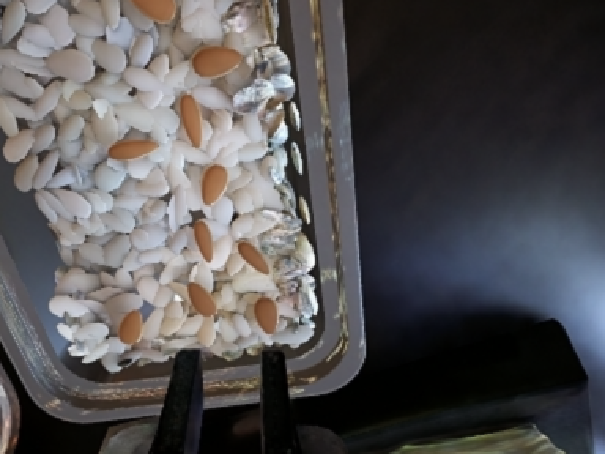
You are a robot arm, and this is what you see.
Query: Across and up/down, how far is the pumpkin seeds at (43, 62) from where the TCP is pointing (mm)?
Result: 64 mm left, 87 mm up
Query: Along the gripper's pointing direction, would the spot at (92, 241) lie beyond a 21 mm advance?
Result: yes
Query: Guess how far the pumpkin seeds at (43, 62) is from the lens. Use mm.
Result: 138 mm
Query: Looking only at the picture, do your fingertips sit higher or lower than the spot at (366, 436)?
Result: higher
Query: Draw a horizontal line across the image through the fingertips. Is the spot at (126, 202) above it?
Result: yes
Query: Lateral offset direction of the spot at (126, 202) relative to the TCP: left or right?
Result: left
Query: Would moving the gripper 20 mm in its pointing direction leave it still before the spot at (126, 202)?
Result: yes
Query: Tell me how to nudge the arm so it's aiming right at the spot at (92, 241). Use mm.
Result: 58 mm left, 21 mm up
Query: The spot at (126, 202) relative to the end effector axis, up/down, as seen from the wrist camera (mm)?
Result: 39 mm up
